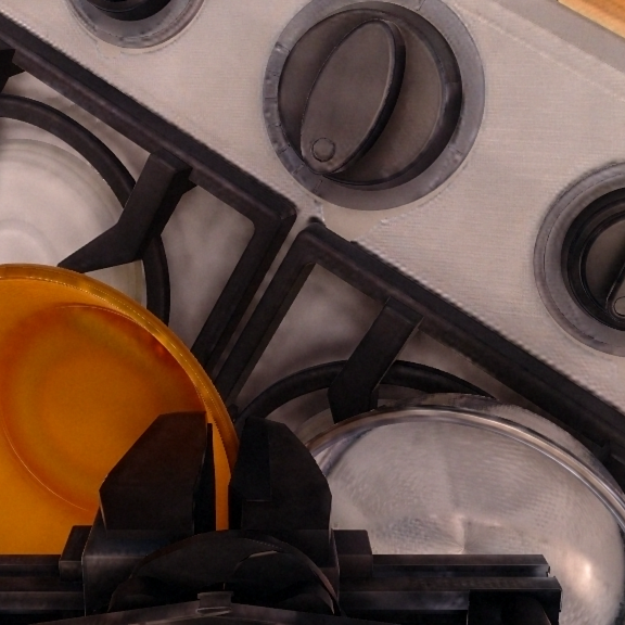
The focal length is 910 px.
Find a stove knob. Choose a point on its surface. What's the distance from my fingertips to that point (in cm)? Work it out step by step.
Where the fingertips would meet: at (228, 470), depth ≈ 17.4 cm
Stove knob: at (347, 68), depth ≈ 21.6 cm
Forward = object depth - fingertip depth = 21.6 - 17.4 = 4.2 cm
Right of the fingertips ≈ 2.7 cm
Down from the fingertips ≈ -8.9 cm
Distance = √(forward² + right² + down²) = √(4.2² + 2.7² + (-8.9)²) = 10.2 cm
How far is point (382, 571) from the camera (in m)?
0.14
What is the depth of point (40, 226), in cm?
27.8
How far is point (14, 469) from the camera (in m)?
0.21
